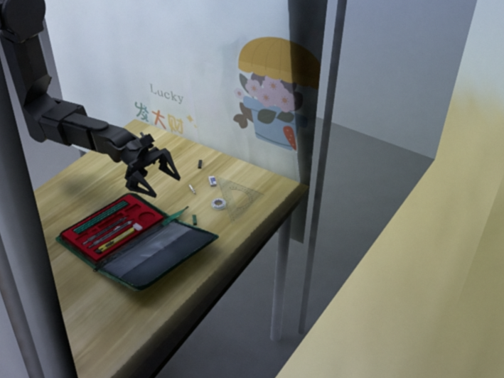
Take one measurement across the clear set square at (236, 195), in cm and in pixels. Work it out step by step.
Physical size: about 10.3 cm
Edges: (224, 199), (255, 190)
Size in the image = sqrt((255 - 224)^2 + (199 - 190)^2) = 32 px
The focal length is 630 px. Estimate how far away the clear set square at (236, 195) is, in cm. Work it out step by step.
Depth = focal length * physical size / size in the image = 630 * 10.3 / 32 = 202.8 cm
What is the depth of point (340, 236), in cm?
293.4
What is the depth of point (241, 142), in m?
2.044
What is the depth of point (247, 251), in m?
1.759
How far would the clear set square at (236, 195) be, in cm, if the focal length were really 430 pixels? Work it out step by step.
Depth = focal length * physical size / size in the image = 430 * 10.3 / 32 = 138.4 cm
